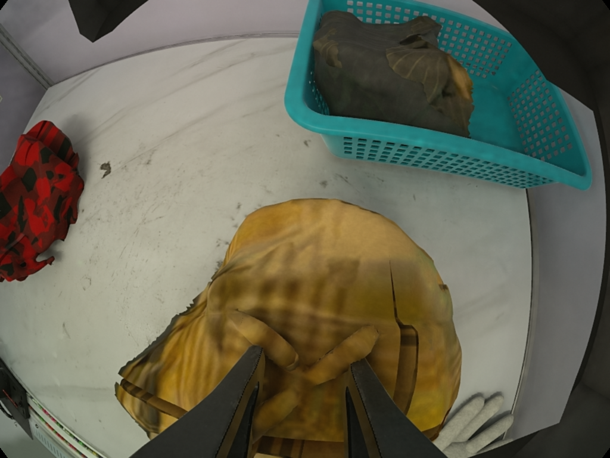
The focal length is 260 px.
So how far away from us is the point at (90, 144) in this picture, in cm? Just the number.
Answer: 31.8
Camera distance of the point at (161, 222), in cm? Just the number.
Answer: 27.3
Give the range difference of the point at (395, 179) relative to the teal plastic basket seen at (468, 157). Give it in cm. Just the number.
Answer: 6.5
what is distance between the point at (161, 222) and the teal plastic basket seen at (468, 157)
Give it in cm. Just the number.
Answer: 33.8
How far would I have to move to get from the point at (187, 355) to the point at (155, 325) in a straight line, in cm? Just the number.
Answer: 17.0
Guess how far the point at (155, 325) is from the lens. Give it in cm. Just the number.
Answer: 24.2
